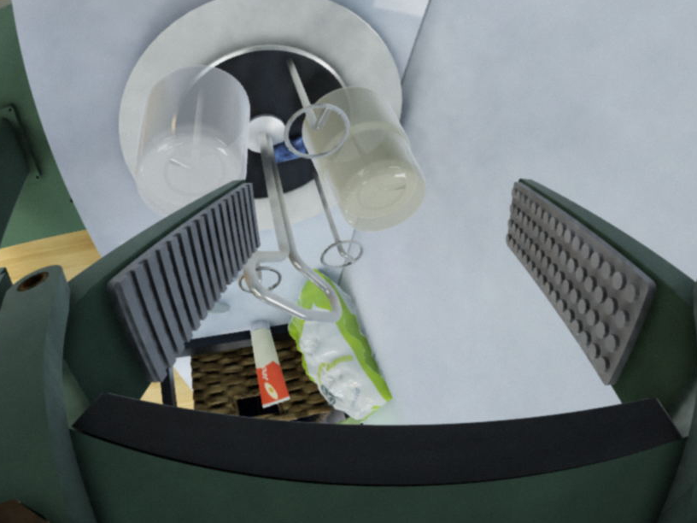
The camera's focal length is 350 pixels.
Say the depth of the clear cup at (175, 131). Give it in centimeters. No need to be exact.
16 cm

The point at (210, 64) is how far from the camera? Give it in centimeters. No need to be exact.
24 cm

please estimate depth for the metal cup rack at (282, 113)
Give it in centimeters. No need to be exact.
30 cm

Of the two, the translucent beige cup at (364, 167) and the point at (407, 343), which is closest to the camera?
the translucent beige cup at (364, 167)

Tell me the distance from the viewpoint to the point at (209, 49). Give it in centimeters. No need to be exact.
24 cm

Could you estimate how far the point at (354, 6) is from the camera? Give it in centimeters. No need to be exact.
25 cm

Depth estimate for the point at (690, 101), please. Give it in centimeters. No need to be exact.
9 cm

